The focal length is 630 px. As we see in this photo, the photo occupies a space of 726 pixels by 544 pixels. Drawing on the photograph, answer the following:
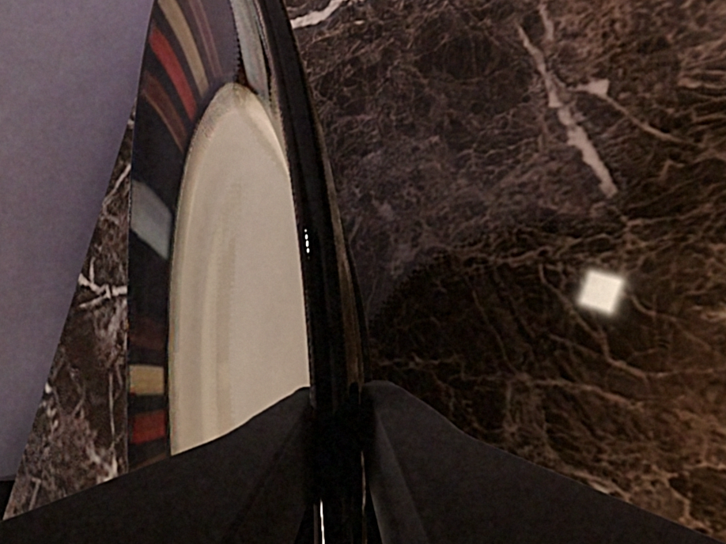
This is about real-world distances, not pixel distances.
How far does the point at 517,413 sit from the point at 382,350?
67 millimetres

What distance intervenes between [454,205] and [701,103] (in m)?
0.094

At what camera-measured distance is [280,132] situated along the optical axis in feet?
0.361

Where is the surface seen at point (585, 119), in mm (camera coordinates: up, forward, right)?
(55, 229, 80)

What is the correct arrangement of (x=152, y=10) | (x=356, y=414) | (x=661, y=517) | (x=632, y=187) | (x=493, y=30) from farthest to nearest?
(x=493, y=30) → (x=632, y=187) → (x=152, y=10) → (x=356, y=414) → (x=661, y=517)

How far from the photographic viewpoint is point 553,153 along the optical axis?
0.235 metres

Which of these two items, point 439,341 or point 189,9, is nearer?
point 189,9

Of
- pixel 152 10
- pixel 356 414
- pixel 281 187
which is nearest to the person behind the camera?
pixel 356 414

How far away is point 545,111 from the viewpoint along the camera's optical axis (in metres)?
0.240

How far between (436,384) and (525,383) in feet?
0.123

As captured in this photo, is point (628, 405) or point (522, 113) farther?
point (522, 113)

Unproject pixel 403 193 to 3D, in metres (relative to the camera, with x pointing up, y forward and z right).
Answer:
(0.035, 0.278, 0.018)

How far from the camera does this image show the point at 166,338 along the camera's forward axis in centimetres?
24.2

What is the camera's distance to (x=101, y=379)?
1.366 ft

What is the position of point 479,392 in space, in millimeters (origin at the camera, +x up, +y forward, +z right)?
(-45, 235, 43)

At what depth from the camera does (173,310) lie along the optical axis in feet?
0.781

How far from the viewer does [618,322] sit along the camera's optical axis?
0.680 ft

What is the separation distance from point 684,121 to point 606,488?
0.120m

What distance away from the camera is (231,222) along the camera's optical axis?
0.620 ft

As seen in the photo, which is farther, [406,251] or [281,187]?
[406,251]

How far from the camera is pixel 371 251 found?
0.930 ft

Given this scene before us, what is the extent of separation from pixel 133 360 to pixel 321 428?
0.216 m

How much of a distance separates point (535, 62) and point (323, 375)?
0.216 m
